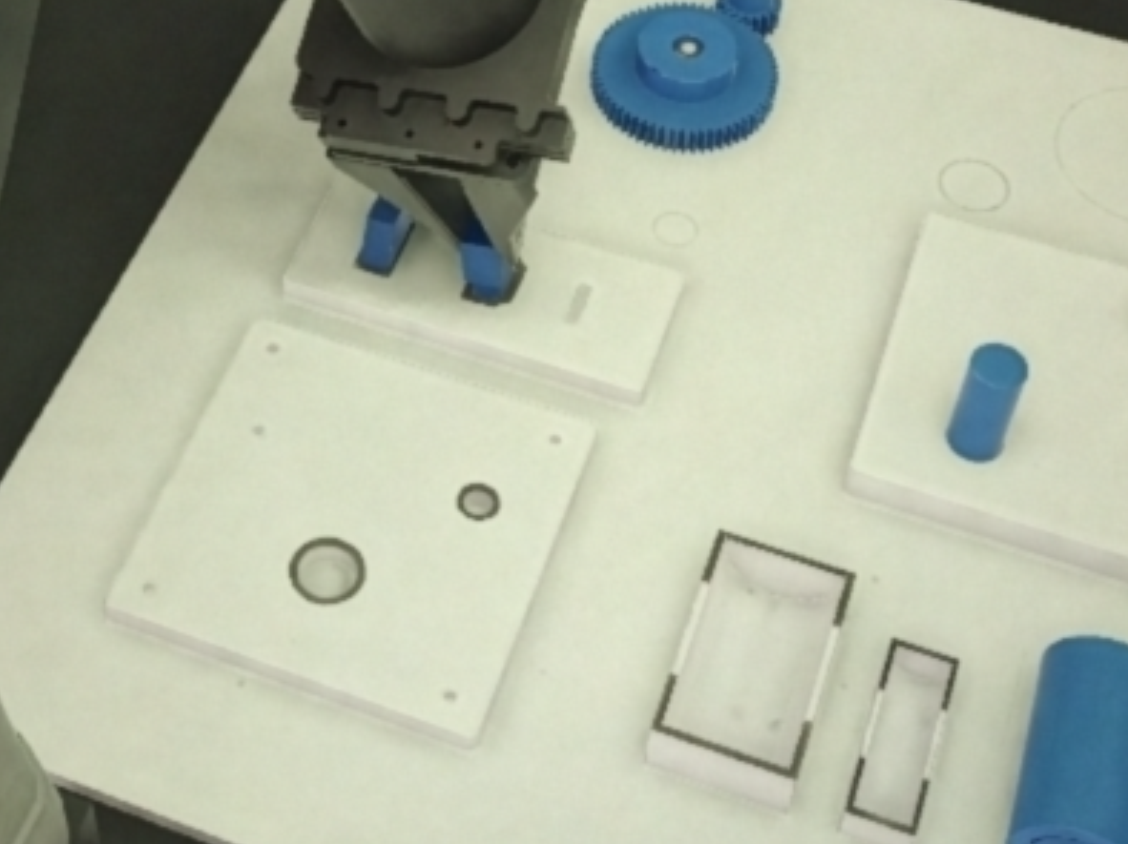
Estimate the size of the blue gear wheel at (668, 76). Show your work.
Actual size: about 6.2 cm
Opposite edges: (589, 68), (775, 87)
Size in pixels = sqrt((775 - 589)^2 + (87 - 68)^2) = 187 px
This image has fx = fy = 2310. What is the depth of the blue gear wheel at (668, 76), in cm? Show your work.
Distance = focal length * actual size / size in pixels = 2310 * 6.2 / 187 = 76.6 cm
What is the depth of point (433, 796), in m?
0.617
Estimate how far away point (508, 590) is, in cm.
64.8
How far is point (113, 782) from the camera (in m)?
0.621
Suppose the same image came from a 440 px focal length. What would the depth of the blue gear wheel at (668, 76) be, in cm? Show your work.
Distance = focal length * actual size / size in pixels = 440 * 6.2 / 187 = 14.6 cm
